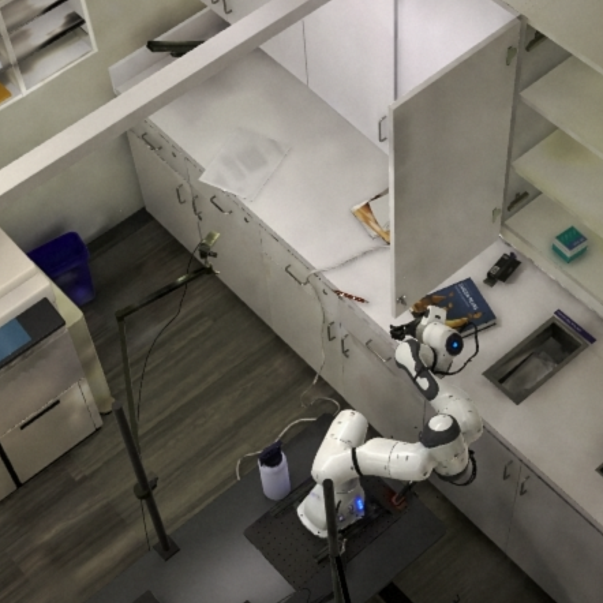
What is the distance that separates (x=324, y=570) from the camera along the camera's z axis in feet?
13.124

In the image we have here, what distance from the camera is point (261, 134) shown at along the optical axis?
4930mm

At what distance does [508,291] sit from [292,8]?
5.112 feet

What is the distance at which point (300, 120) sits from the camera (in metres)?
4.959

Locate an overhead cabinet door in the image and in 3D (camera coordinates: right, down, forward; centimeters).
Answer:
(437,214), at (38.1, -24.3, 359.0)

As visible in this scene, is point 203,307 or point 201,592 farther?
point 203,307

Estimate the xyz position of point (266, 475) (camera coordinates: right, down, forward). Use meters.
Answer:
(-0.110, 0.548, 4.030)

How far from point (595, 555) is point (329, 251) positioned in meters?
1.392

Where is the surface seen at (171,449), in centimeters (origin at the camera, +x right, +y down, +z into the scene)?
(-52.5, 59.6, 515.3)

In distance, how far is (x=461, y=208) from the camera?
144.39 inches

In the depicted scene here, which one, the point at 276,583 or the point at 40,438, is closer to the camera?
the point at 276,583

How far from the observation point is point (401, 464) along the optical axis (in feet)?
12.005

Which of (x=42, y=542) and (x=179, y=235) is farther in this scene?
(x=179, y=235)

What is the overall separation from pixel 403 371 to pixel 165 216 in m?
1.580

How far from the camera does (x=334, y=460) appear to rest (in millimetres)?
3742

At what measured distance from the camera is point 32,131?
4.978 m

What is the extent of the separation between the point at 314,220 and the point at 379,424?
0.867 meters

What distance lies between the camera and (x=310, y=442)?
428.3cm
